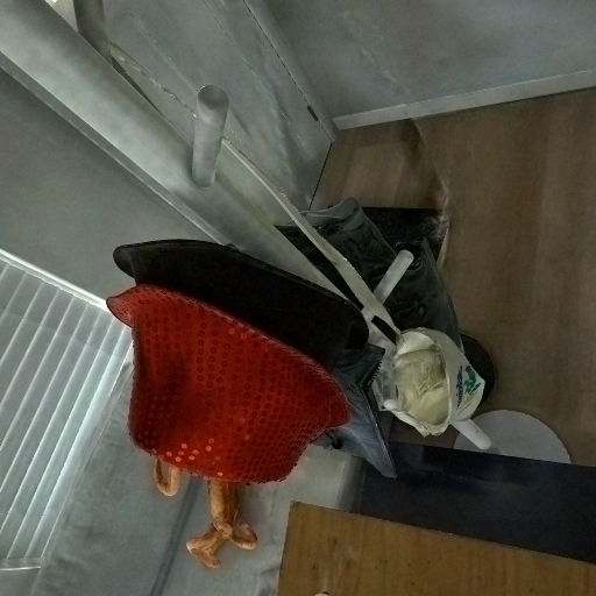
How far does point 476,573 lie from the point of view of this shot? Answer: ~24.7 inches.
How far does point 162,455 lie from the point of view of this shot? Answer: ~12.4 inches.
How far does the red hat at pixel 201,418 lie from the point of view of this shot? Answer: ~12.4 inches.
How far does the coat stand at pixel 25,42 lie from the point of view of this shot? Answer: ~9.0 inches.
